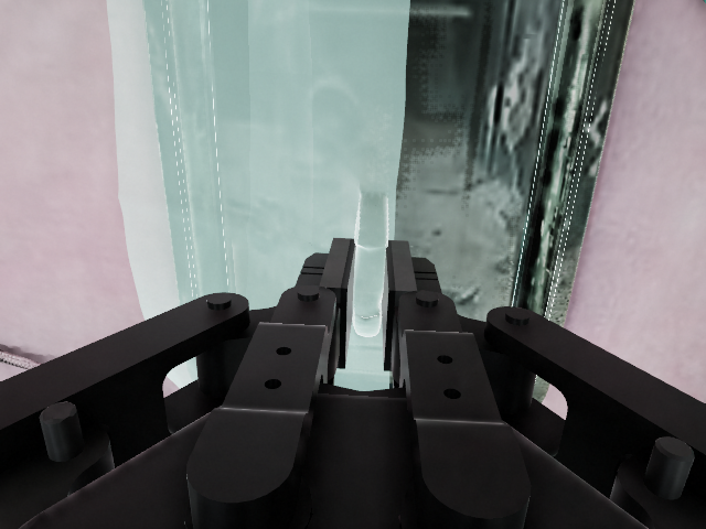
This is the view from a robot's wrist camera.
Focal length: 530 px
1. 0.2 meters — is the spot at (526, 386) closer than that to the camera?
Yes
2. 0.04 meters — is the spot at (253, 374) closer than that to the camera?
No
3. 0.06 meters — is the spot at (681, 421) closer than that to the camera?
No
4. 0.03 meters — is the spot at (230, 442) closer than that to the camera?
No
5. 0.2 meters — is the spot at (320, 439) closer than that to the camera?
Yes
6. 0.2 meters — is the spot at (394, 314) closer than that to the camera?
Yes
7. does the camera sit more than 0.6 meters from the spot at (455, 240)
No
